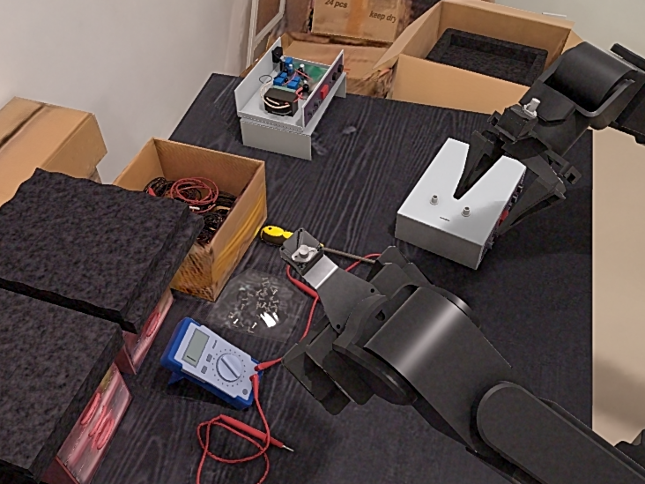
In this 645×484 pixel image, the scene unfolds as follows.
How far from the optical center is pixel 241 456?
2.680 feet

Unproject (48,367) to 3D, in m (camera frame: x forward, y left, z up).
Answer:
(0.712, 0.314, -0.143)

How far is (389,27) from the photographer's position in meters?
2.19

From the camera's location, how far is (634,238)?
6.792ft

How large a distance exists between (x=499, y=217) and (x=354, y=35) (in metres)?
1.40

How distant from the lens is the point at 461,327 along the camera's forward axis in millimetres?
414

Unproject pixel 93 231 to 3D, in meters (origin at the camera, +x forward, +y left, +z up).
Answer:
(0.837, 0.307, 0.014)

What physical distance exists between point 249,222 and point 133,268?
0.857 ft

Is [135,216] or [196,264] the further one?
[196,264]

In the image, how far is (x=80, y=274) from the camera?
31.04 inches

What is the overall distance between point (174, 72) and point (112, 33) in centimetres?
37.8

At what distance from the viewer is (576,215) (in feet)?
3.58

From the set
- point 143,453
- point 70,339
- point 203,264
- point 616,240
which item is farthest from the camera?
point 616,240

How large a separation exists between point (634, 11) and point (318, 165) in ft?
5.59

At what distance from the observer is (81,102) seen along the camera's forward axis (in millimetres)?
1612

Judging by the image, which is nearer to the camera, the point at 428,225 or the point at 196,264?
the point at 196,264

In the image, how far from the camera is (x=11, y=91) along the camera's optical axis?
1.36 metres
